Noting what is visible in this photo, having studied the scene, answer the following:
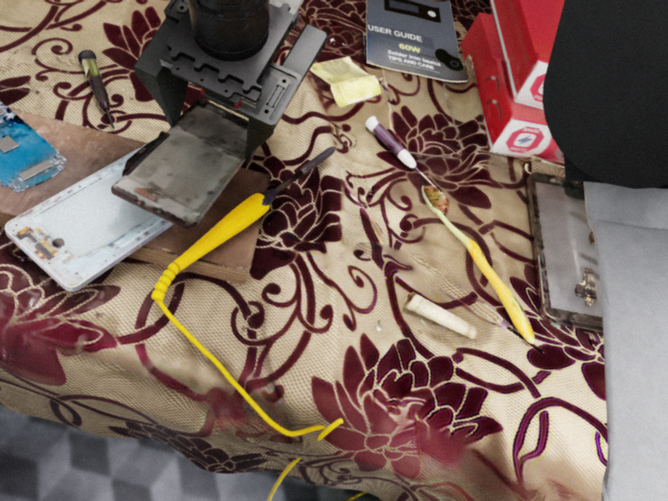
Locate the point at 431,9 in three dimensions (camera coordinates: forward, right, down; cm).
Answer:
(90.8, 13.8, -34.4)

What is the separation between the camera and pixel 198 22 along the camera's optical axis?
0.435 m

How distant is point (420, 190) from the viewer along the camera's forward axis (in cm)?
67.2

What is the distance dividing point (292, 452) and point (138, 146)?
0.306 m

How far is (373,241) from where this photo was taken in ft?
2.001

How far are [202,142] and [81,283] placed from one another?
157 millimetres

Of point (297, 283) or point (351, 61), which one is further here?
point (351, 61)

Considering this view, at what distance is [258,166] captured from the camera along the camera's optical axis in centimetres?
62.9

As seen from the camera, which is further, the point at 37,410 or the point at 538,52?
the point at 538,52

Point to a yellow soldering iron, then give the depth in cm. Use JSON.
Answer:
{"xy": [257, 207], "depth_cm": 54.7}

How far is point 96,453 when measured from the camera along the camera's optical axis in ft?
3.444

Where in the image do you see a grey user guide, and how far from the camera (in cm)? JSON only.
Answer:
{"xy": [420, 33], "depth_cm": 86.0}

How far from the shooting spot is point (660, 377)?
0.280 m

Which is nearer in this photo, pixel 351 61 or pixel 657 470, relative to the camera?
pixel 657 470

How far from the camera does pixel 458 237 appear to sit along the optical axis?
642 mm

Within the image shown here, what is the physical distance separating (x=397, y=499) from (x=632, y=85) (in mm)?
484

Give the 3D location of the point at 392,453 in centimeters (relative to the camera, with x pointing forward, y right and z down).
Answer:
(52.4, 4.8, 16.8)

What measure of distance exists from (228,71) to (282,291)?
188 mm

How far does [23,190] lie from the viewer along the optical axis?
0.512 meters

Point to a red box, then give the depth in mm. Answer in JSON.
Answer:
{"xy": [528, 131], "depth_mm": 719}
